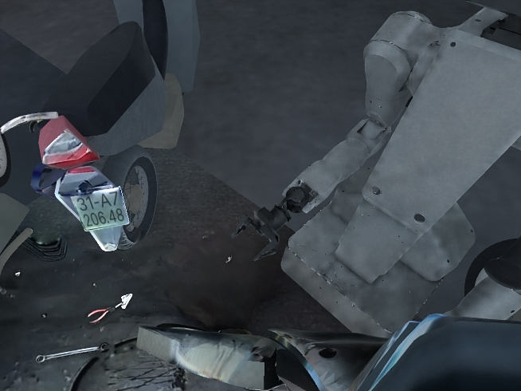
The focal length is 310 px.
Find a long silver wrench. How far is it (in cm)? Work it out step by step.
Location: (95, 349)
Edges: (36, 358), (103, 347)
Size in pixels = √((103 − 36)² + (358 − 347)²) = 68 px
Actual size ≈ 26.5 cm
Distance from the camera = focal length × actual size ÷ size in pixels = 310 × 26.5 ÷ 68 = 120.8 cm
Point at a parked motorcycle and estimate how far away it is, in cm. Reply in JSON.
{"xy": [102, 108], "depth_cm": 91.7}
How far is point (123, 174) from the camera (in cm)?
122.3
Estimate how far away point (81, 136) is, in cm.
88.4
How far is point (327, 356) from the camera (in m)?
0.484
